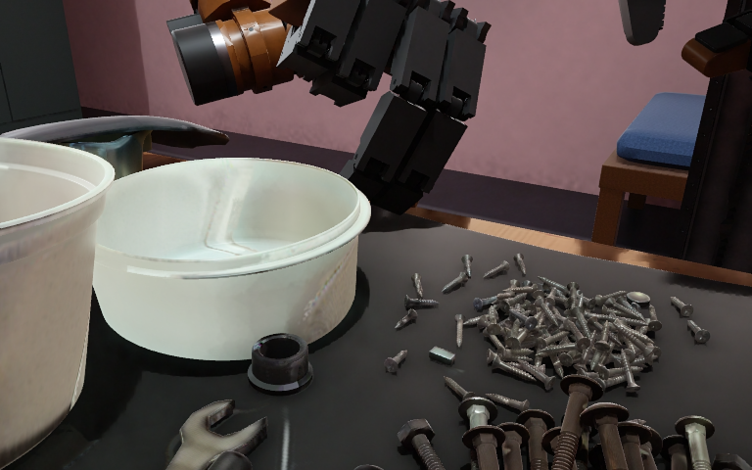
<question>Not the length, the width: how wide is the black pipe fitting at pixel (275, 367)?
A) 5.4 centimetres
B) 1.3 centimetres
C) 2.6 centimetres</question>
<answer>C</answer>
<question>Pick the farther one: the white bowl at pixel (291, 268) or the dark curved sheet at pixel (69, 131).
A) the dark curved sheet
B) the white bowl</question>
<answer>A</answer>
